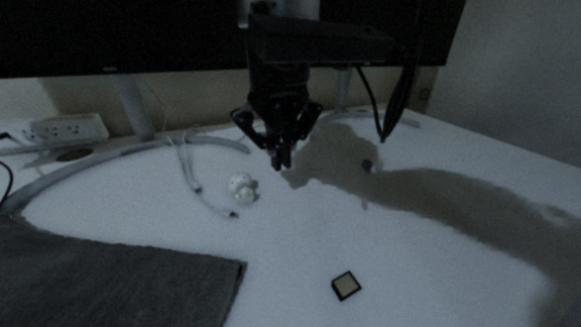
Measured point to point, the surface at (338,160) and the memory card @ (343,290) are 30.1 cm apart.
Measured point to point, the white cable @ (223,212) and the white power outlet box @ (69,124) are 48.9 cm apart.
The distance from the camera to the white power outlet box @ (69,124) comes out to 51.2 cm.
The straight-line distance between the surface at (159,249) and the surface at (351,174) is 36.2 cm.
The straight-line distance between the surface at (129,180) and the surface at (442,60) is 93.4 cm.
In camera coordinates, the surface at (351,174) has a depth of 44.2 cm.
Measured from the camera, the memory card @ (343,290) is 23.9 cm away.
